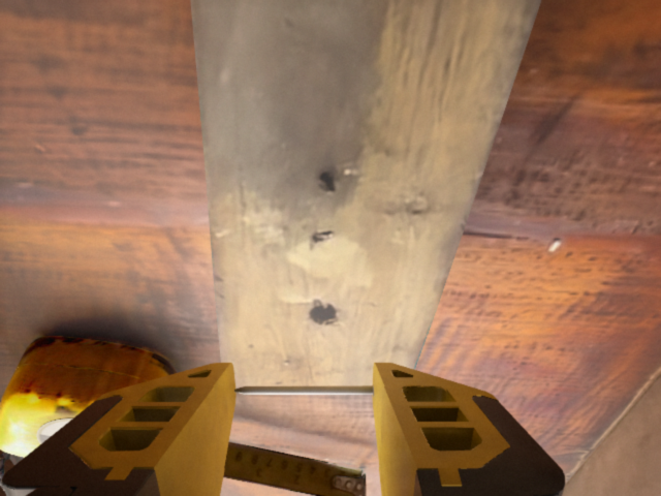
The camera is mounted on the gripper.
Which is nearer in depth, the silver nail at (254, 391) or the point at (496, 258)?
The silver nail at (254, 391).
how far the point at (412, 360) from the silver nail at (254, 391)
7.2 cm.
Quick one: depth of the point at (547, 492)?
8.9 cm.
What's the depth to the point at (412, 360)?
20.4 cm.
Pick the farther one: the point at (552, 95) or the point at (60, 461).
The point at (552, 95).
